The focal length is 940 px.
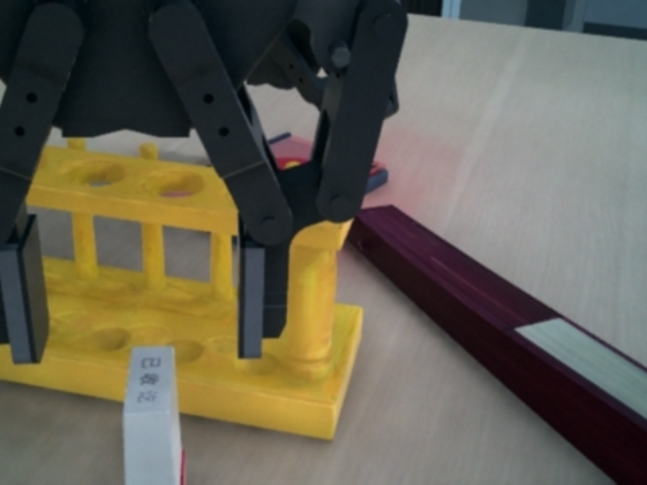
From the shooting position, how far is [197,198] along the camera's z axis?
1.091 ft

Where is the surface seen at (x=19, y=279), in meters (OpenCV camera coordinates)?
(-0.080, 0.010, 0.245)

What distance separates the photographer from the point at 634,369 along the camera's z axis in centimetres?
36.6

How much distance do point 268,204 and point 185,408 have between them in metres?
0.149

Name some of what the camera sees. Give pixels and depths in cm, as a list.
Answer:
- dark red folding fan (554, 357): 37.4 cm

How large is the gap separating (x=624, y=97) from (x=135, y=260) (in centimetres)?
44.5

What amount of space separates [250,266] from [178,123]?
4.4cm

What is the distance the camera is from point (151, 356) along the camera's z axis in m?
0.288

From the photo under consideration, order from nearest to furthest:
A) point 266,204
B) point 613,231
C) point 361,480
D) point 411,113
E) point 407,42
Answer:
point 266,204 → point 361,480 → point 613,231 → point 411,113 → point 407,42

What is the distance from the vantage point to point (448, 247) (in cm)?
46.4

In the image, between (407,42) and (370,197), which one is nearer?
(370,197)

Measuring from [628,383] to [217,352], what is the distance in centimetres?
16.0

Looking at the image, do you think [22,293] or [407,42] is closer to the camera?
[22,293]

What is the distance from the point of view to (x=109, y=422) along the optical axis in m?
0.361

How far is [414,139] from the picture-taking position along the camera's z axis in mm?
643

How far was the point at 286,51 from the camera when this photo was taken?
504 mm

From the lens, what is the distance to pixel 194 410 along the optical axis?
36.4 cm

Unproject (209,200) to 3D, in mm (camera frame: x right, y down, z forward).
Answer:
(-40, -15, 332)
